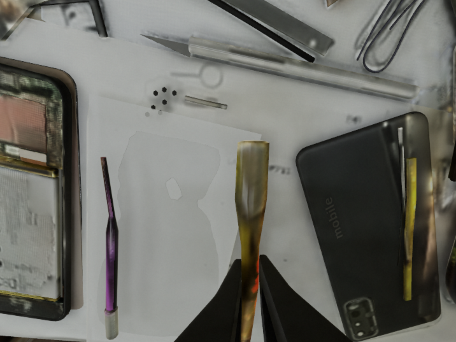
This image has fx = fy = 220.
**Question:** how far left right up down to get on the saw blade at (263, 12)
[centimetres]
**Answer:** right 0.7 cm, up 11.7 cm

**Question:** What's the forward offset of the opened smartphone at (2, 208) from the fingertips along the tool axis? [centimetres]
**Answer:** 2.8 cm

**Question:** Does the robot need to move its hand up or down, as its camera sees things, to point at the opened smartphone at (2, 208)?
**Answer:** up

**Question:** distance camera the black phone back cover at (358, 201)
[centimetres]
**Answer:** 13.4 cm

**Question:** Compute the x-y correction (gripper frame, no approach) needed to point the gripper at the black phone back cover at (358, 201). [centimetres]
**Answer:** right 6.8 cm, up 1.9 cm

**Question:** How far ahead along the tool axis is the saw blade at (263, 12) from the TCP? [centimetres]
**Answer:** 4.2 cm

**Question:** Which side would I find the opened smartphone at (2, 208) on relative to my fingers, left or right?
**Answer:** left

